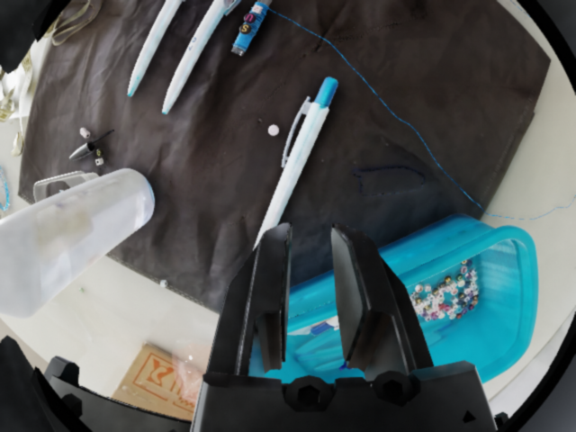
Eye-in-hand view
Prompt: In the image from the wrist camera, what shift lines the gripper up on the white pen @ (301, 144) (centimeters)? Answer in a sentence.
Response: To point right at the white pen @ (301, 144), I need to shift 0.3 cm left and 1.4 cm up.

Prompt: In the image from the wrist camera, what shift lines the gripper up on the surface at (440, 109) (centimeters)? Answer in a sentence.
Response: To point right at the surface at (440, 109), I need to shift 9.1 cm right and 4.2 cm up.

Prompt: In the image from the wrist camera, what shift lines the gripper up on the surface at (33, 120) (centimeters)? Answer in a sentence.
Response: To point right at the surface at (33, 120), I need to shift 25.8 cm left and 5.3 cm up.

